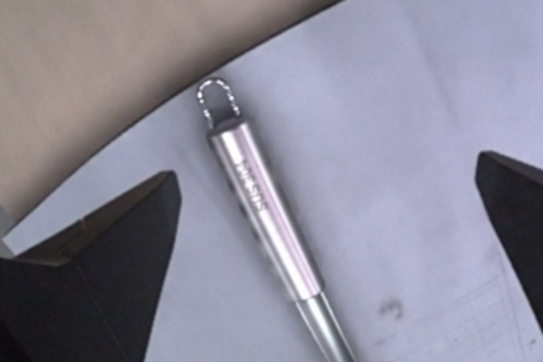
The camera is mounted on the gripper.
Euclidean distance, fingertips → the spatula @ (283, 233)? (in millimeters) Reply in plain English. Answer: Around 80 millimeters, I'd say.
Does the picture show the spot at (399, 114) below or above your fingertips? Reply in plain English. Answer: In the picture, the spot at (399, 114) is above the fingertips.
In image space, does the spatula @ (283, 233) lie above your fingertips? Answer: No.
